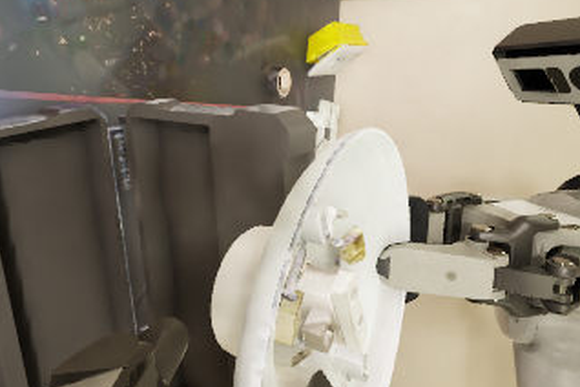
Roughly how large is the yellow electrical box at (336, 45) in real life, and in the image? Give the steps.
Actual span ≈ 10.5 cm
Edge pixels: (310, 63), (359, 31)
Span in the image = √((359 − 310)² + (63 − 31)²) = 59 px
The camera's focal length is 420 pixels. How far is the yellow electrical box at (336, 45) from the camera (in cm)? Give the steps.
Distance = focal length × actual span ÷ span in the image = 420 × 10.5 ÷ 59 = 74.7 cm
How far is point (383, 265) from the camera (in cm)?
19.8
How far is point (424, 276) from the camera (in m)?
0.193
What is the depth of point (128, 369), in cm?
8.2
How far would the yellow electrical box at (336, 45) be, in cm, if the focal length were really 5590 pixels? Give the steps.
Distance = focal length × actual span ÷ span in the image = 5590 × 10.5 ÷ 59 = 994.8 cm
